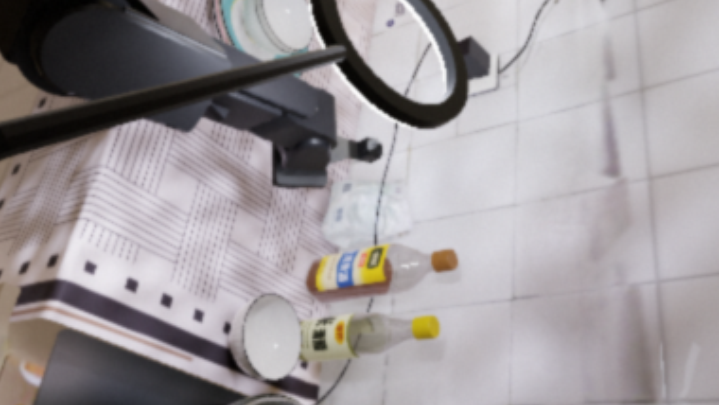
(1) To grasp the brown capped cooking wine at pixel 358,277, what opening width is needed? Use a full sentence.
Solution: The breadth of the brown capped cooking wine at pixel 358,277 is about 0.074 m.
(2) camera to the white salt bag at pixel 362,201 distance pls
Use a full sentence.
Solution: Looking through the camera, the white salt bag at pixel 362,201 is about 1.191 m away.
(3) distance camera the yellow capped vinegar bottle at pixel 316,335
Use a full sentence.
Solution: In this image, the depth of the yellow capped vinegar bottle at pixel 316,335 is roughly 1.059 m.
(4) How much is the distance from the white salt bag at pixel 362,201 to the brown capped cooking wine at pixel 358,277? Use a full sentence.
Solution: A straight line from the white salt bag at pixel 362,201 to the brown capped cooking wine at pixel 358,277 would be 0.153 m long.
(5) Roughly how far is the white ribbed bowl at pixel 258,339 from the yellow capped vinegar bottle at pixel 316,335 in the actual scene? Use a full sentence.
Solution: The estimated distance from the yellow capped vinegar bottle at pixel 316,335 to the white ribbed bowl at pixel 258,339 is 0.085 m.
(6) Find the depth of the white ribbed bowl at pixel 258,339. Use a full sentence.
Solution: In this image, the depth of the white ribbed bowl at pixel 258,339 is roughly 1.030 m.
